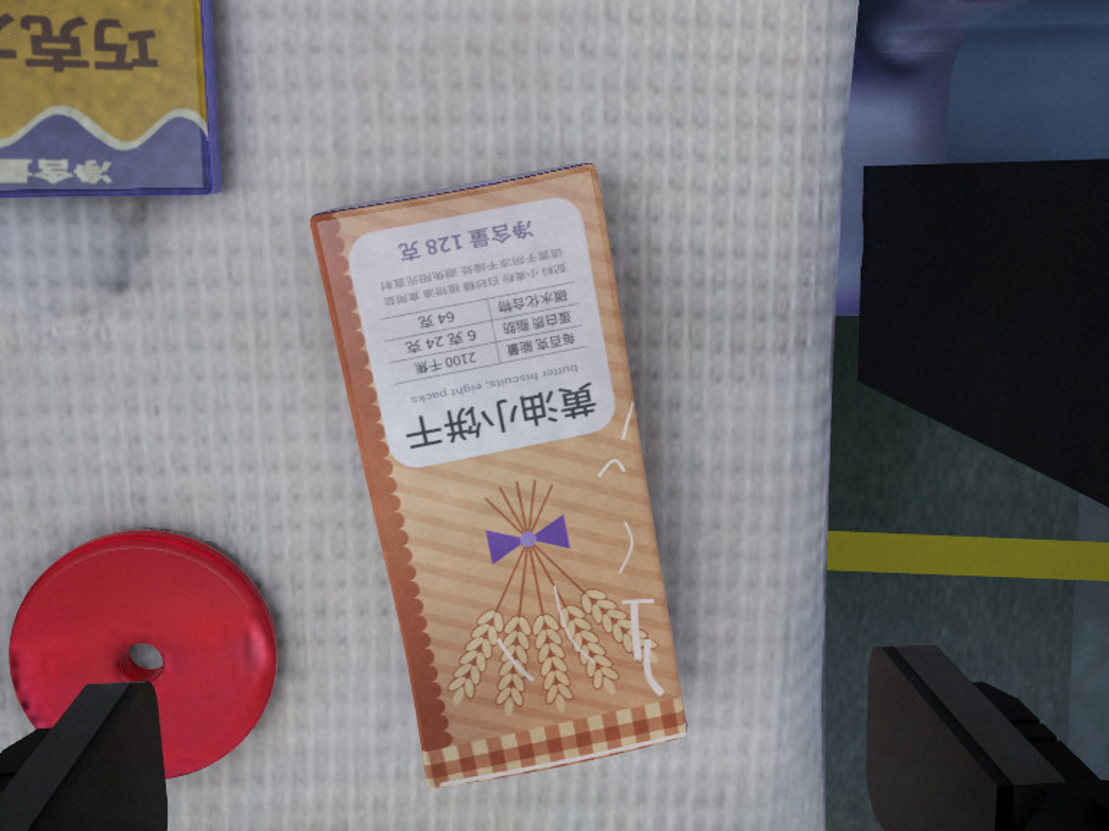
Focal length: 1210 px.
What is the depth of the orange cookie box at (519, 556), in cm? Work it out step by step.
True size ~ 19.7 cm
Opposite edges: (451, 186), (559, 767)
Apparent size = sqrt((559 - 451)**2 + (767 - 186)**2) = 591 px
Distance = focal length * true size / apparent size = 1210 * 19.7 / 591 = 40.3 cm
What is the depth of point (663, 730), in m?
0.415
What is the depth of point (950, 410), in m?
0.653
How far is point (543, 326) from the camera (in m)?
0.385
